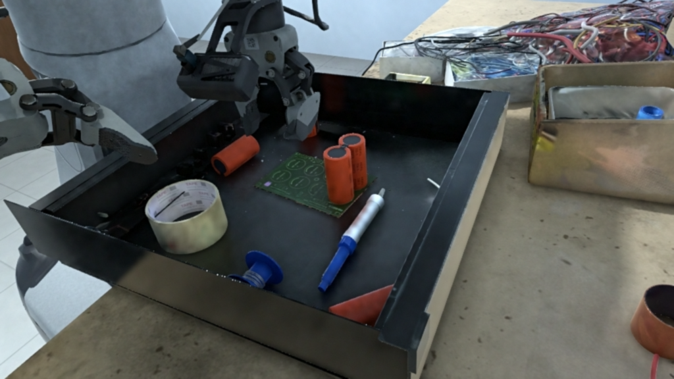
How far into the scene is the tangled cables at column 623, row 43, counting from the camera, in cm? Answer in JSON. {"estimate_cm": 72.6}
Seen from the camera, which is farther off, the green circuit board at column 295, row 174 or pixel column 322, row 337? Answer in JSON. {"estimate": "green circuit board at column 295, row 174"}
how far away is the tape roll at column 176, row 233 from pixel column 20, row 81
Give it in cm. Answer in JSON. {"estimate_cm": 26.7}
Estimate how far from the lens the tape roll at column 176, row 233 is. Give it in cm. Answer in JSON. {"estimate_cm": 51.9}
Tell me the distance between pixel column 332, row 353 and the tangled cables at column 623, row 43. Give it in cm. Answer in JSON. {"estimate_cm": 70.6}
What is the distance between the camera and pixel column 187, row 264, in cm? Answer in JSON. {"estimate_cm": 40.3}
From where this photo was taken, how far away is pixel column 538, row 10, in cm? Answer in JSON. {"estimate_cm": 120.5}
